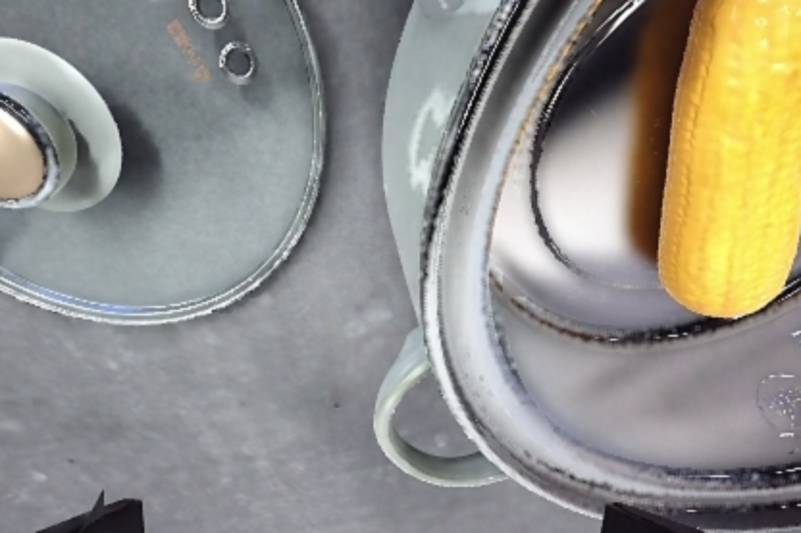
To face the yellow corn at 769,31 head-on, the hand should translate 11.3 centimetres right and 9.6 centimetres up.
Expressed in the hand's own frame, the displacement to the point at 103,120 is 10.7 centimetres left, 8.1 centimetres up and 13.3 centimetres forward.
The lateral move that lines the hand up with the point at 349,66 is 0.7 centimetres left.
Lining my fingers up with the point at 341,295 takes a sideways move of 1.3 centimetres left.
The vertical component of the point at 349,66's offset from the gripper axis, in the wrist image, is 10.8 centimetres up.
